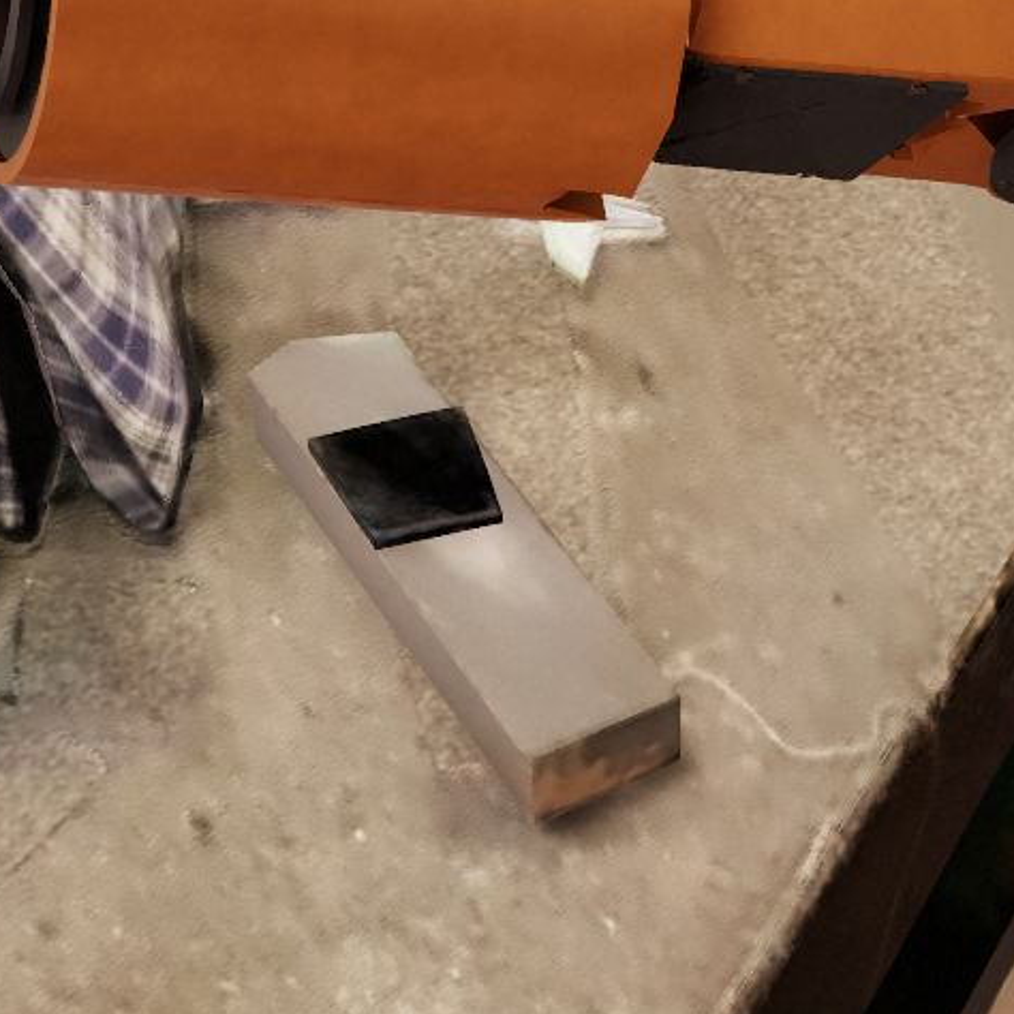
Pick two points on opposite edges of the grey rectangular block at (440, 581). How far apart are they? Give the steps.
Real size ≈ 5.4 cm
Endpoints: (387, 620), (536, 513)
Size in the image = √((536 - 387)² + (620 - 513)²) = 183 px
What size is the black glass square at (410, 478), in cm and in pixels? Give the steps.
Real size ≈ 4.5 cm
Endpoints: (338, 495), (485, 462)
Size in the image = √((485 - 338)² + (495 - 462)²) = 151 px
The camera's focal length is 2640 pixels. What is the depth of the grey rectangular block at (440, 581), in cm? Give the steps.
Distance from the camera = focal length × real size / size in the image = 2640 × 5.4 / 183 = 77.9 cm
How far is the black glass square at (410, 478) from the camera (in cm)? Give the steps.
Distance from the camera = focal length × real size / size in the image = 2640 × 4.5 / 151 = 78.7 cm
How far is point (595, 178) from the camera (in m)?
0.382
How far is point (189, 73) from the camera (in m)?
0.346
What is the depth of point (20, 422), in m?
0.815
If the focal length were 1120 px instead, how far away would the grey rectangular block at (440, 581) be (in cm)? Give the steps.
Distance from the camera = focal length × real size / size in the image = 1120 × 5.4 / 183 = 33.0 cm
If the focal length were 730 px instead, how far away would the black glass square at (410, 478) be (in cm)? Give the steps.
Distance from the camera = focal length × real size / size in the image = 730 × 4.5 / 151 = 21.8 cm
